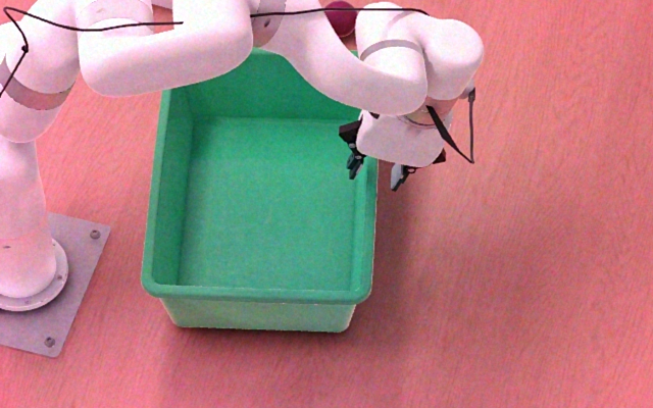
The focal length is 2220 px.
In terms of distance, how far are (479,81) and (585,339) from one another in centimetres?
45.5

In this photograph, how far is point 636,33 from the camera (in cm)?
325.5

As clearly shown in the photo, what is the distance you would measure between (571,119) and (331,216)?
0.38 metres

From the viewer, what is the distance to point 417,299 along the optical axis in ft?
9.82

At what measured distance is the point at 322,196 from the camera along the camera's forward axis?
3.08m

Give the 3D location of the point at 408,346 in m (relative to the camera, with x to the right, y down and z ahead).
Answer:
(0.109, 0.189, 2.950)

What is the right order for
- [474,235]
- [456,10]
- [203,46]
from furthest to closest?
[456,10] > [474,235] > [203,46]

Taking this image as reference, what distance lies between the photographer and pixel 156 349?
295.1 cm

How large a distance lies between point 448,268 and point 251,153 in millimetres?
332

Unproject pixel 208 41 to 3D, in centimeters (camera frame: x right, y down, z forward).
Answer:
(-13.3, -18.4, 250.7)

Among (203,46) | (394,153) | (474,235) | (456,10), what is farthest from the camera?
(456,10)

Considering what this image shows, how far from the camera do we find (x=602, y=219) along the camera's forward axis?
10.054 feet

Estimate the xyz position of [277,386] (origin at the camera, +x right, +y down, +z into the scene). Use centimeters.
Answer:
(-6.5, 23.9, 291.7)

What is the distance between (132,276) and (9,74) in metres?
0.47

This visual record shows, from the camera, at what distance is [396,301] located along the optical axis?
299.1 cm

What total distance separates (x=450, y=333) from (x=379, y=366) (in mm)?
109

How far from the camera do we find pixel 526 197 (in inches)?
121.55

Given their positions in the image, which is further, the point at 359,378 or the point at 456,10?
the point at 456,10

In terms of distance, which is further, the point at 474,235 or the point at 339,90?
the point at 474,235

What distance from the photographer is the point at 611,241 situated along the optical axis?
3.04m

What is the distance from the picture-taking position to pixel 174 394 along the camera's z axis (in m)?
2.91

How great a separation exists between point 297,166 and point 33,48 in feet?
2.02

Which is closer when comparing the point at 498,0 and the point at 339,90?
the point at 339,90
